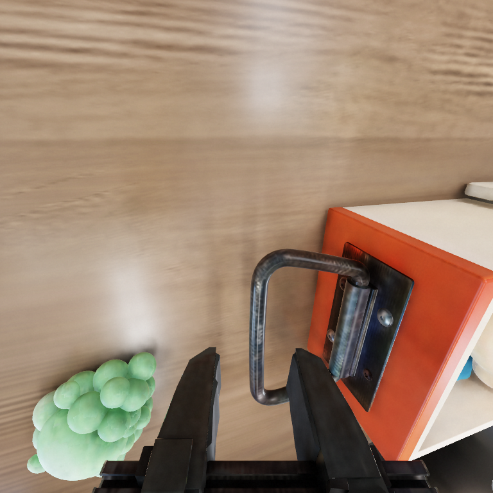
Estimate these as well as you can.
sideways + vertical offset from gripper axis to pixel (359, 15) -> right: 1.9 in and up: 5.6 in
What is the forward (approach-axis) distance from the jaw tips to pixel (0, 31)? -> ~1.2 in
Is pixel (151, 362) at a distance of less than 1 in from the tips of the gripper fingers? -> no
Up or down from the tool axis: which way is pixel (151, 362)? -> down
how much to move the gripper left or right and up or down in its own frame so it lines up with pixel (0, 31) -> left: 3.4 in and up: 4.9 in
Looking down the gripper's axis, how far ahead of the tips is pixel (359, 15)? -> ~3.0 in
